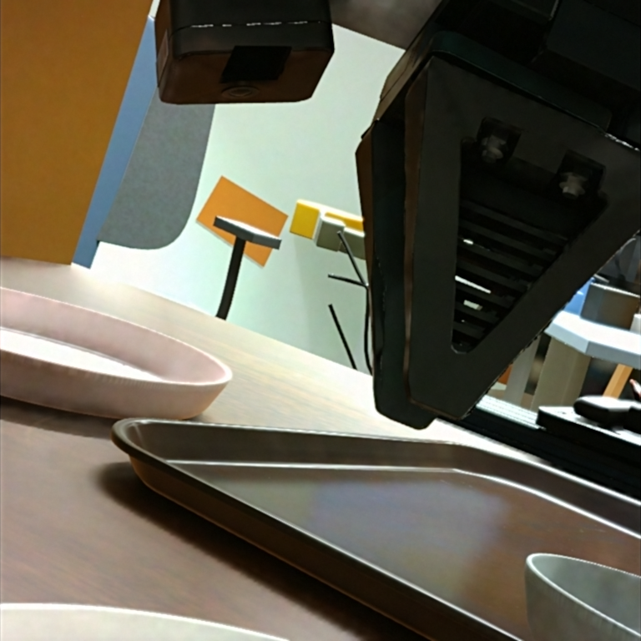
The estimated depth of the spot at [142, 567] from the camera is forty-three centimetres.
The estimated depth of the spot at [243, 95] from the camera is thirty-seven centimetres.
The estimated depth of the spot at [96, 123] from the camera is one hundred fourteen centimetres.
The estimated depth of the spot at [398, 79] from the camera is thirty-seven centimetres.
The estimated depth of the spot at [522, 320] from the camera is thirty-three centimetres.
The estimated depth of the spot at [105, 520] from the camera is forty-seven centimetres.
